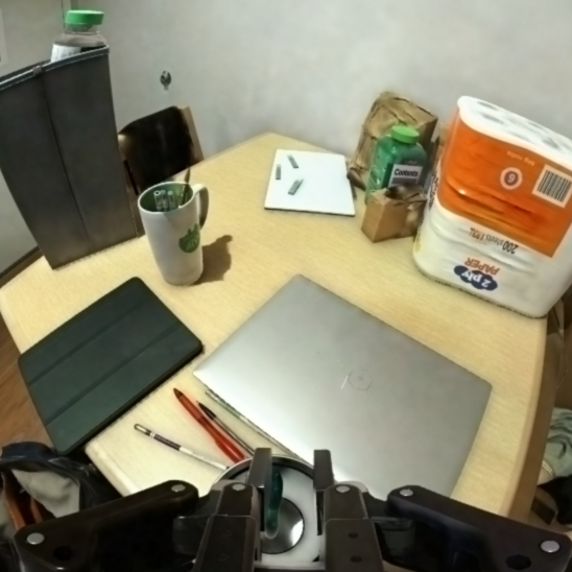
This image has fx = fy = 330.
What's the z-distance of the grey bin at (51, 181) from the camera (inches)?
16.5 in
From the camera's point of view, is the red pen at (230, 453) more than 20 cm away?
yes
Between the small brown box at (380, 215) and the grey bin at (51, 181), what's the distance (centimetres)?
56.6 cm
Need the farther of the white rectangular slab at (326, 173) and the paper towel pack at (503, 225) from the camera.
the white rectangular slab
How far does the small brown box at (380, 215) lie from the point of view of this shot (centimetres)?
56.7 cm
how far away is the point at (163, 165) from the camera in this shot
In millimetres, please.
868 mm
